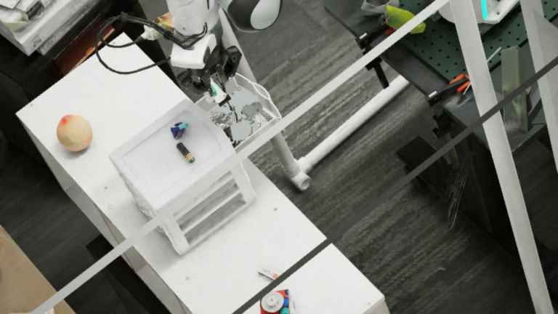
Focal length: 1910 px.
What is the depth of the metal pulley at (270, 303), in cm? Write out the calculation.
Real size ≈ 4.5 cm
Edge pixels: (264, 310), (281, 293)
Size in pixels = √((281 − 264)² + (310 − 293)²) = 24 px
Distance from the camera = focal length × real size / size in pixels = 1910 × 4.5 / 24 = 358.1 cm
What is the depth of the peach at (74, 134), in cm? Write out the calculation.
Real size ≈ 7.7 cm
Edge pixels: (74, 114), (74, 151)
Size in pixels = 151 − 114 = 37 px
Distance from the camera = focal length × real size / size in pixels = 1910 × 7.7 / 37 = 397.5 cm
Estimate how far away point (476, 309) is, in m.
4.54
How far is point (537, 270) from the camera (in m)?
3.53
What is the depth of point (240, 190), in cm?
377.9
